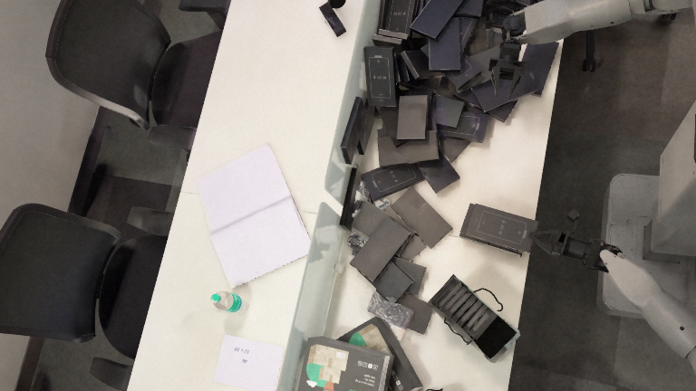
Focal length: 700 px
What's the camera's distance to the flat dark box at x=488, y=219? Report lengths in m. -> In this image, the depth of the flat dark box at x=488, y=219 is roughly 2.02 metres.
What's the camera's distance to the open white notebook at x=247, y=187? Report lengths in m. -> In this image, the depth of the open white notebook at x=247, y=187 is roughly 2.37 metres.
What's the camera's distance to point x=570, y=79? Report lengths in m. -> In this image, the depth of point x=570, y=79 is roughly 2.94 metres.
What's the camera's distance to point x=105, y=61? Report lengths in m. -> In this image, the depth of point x=105, y=61 is roughly 2.58 metres.
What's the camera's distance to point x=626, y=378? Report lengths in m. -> In this image, the depth of point x=626, y=378 is roughly 2.61 metres.
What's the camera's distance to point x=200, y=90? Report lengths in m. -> In this image, the depth of point x=200, y=90 is roughly 2.74 metres.
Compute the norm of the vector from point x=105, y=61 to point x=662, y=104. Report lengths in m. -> The estimated distance from point x=662, y=104 to point x=105, y=61 is 2.19 metres.
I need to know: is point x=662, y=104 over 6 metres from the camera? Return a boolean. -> false
